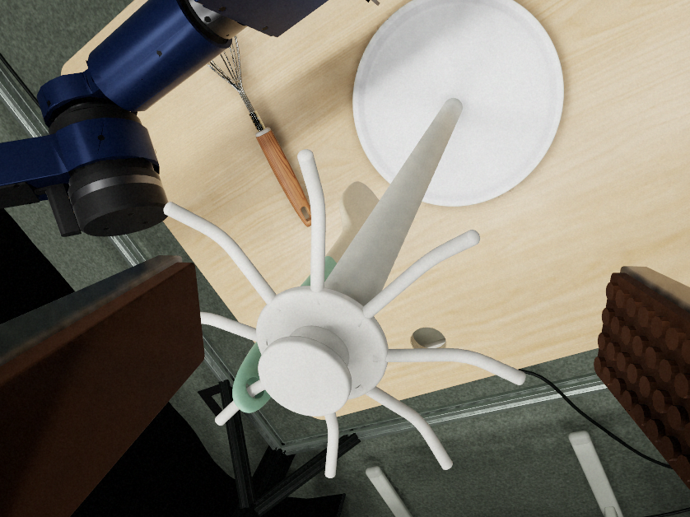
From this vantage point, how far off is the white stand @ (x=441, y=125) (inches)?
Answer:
14.4 in
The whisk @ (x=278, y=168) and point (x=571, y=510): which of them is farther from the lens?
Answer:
point (x=571, y=510)
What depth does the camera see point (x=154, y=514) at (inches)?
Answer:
63.9 in
